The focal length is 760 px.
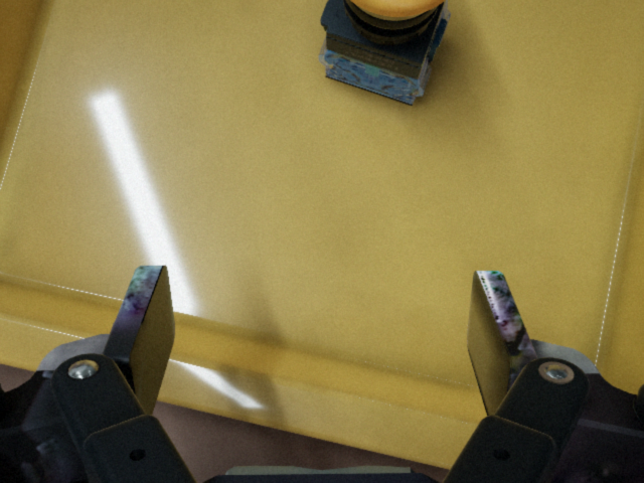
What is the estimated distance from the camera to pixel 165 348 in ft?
0.582

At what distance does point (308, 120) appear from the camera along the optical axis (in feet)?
0.879

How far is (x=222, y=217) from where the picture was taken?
0.264 meters

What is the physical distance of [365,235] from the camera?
0.262 m

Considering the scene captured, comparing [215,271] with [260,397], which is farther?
[215,271]

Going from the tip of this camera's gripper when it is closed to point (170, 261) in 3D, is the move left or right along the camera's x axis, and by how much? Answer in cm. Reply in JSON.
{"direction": "left", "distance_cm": 5.1}

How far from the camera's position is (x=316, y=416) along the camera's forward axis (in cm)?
22.4

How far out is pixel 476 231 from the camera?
0.856 feet

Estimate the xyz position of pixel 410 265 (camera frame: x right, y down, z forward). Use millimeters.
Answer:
(30, 8, 260)

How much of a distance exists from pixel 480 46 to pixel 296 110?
0.070m

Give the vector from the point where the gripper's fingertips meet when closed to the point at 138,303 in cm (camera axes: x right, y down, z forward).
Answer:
(-3.8, 0.3, -2.8)

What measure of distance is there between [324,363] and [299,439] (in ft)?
0.096

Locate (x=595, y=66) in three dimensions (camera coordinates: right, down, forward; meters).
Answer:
(0.097, -0.062, 0.268)

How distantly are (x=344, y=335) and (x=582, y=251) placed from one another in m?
0.086

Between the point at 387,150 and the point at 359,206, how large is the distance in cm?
2.2

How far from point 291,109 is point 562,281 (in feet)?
0.365

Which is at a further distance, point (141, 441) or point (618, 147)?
point (618, 147)

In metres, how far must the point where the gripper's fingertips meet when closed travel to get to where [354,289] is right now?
0.070

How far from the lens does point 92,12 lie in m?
0.275

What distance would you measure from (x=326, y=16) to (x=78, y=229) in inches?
4.43

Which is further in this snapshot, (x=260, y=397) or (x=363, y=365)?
(x=363, y=365)

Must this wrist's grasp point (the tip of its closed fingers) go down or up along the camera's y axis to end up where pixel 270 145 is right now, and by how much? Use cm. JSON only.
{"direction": "up", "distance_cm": 4.4}

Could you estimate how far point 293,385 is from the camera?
0.741 ft

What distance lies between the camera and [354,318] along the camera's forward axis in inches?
10.15

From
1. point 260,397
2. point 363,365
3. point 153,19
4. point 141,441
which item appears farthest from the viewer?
point 153,19

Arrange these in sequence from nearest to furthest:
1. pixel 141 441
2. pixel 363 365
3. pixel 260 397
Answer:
pixel 141 441
pixel 260 397
pixel 363 365

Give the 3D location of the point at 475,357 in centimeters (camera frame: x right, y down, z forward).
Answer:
(3.6, 2.7, 17.8)
